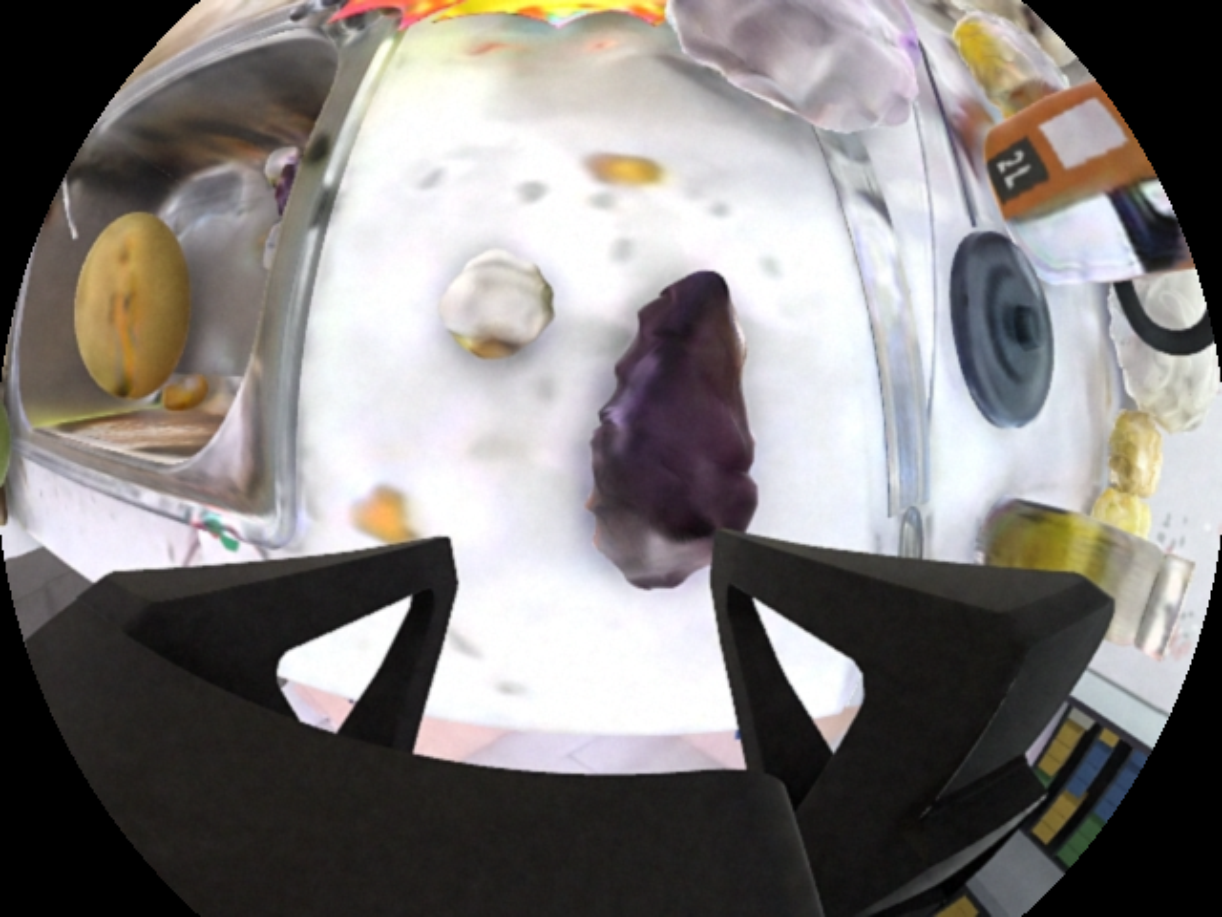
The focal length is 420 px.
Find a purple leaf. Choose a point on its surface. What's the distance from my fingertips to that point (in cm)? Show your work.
Where the fingertips would meet: at (579, 561), depth ≈ 9.6 cm
Purple leaf: at (653, 417), depth ≈ 14.7 cm
Forward = object depth − fingertip depth = 14.7 − 9.6 = 5.1 cm
Right of the fingertips ≈ 2.2 cm
Down from the fingertips ≈ -3.8 cm
Straight-line distance = √(forward² + right² + down²) = √(5.1² + 2.2² + (-3.8)²) = 6.7 cm
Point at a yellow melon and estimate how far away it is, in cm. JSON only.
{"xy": [159, 302], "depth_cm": 21.5}
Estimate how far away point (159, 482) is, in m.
0.153
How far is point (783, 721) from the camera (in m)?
0.060
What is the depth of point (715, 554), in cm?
9.2
